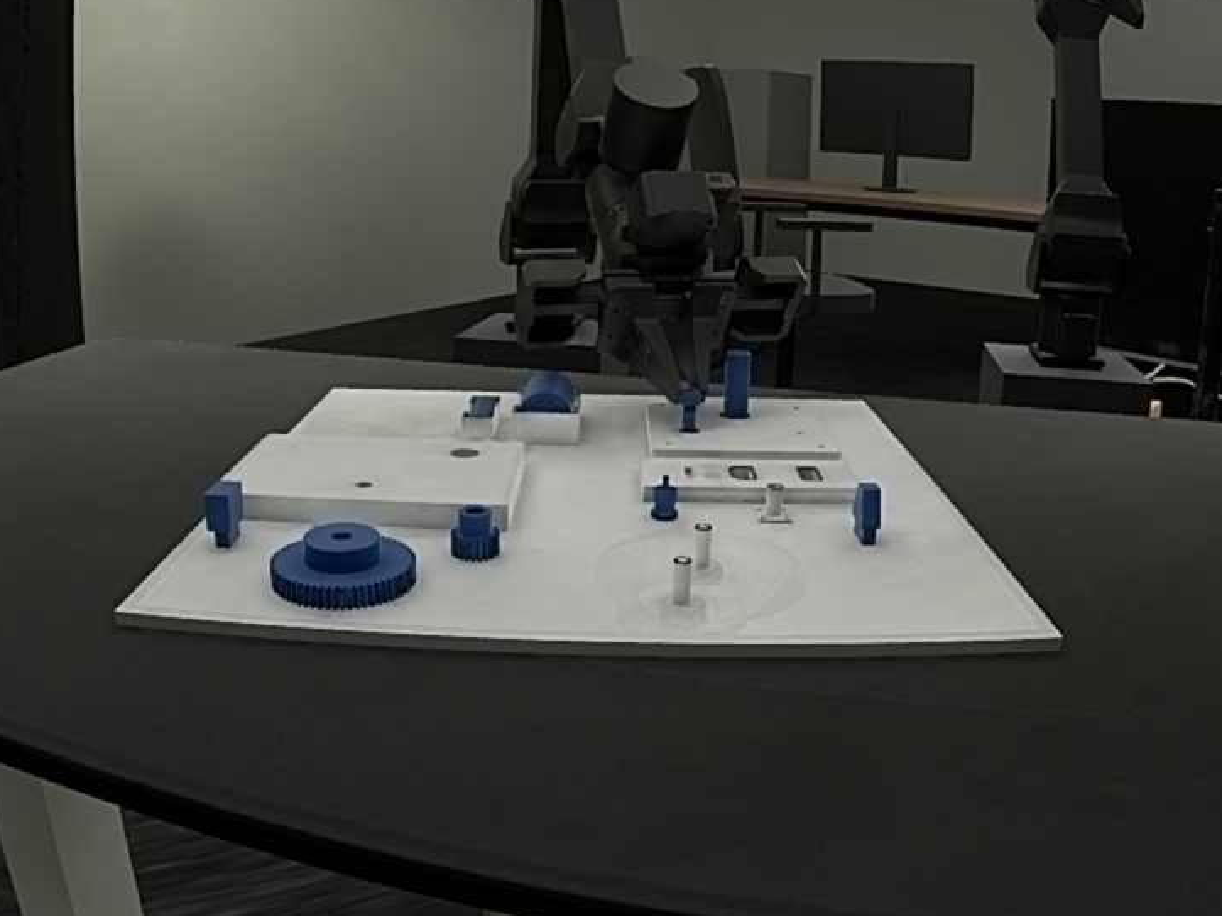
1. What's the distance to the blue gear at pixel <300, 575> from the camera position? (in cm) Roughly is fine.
44
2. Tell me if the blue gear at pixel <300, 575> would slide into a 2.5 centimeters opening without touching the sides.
no
